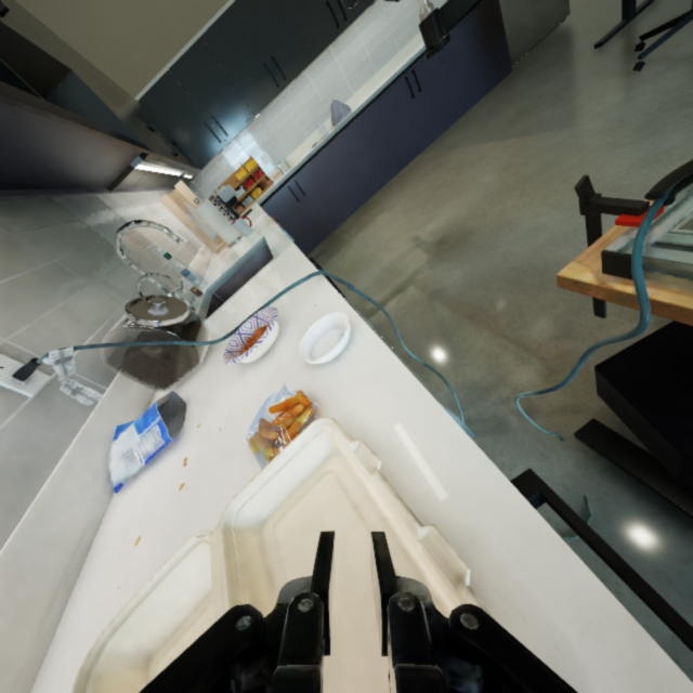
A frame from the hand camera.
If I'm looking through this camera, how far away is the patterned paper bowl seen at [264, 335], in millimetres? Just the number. 496
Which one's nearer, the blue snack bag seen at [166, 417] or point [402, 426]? point [402, 426]
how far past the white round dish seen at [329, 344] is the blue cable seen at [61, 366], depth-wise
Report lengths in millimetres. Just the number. 131
